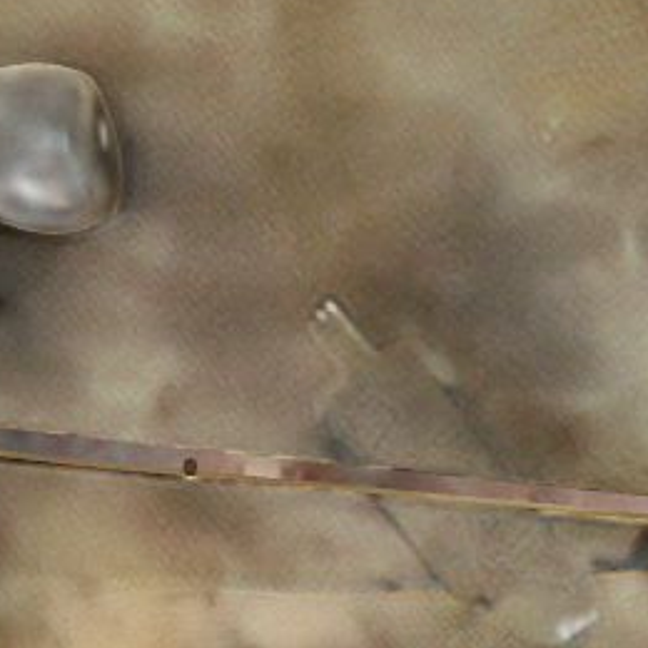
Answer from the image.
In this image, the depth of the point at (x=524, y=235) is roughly 181 millimetres.
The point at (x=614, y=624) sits 165 millimetres from the camera.
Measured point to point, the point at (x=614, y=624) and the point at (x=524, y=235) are 108 millimetres apart.
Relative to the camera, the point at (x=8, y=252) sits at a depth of 181 millimetres.
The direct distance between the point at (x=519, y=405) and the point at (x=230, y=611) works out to 96 millimetres.
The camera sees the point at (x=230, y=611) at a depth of 166 millimetres.
